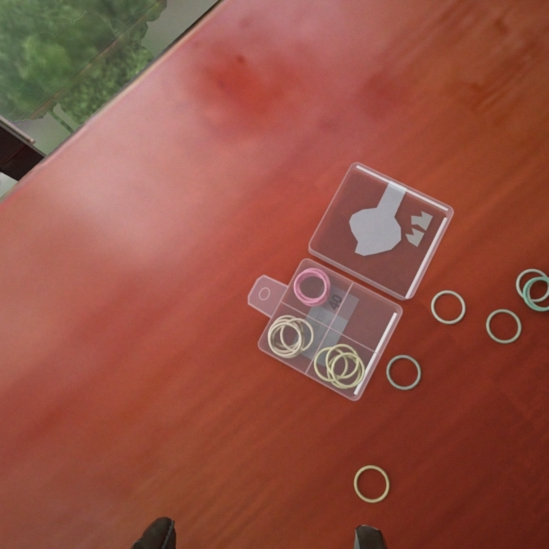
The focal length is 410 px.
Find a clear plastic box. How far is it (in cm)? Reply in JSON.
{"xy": [380, 237], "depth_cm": 25.7}
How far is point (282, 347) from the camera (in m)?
0.249
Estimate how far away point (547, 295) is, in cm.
24.8
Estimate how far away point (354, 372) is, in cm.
24.2
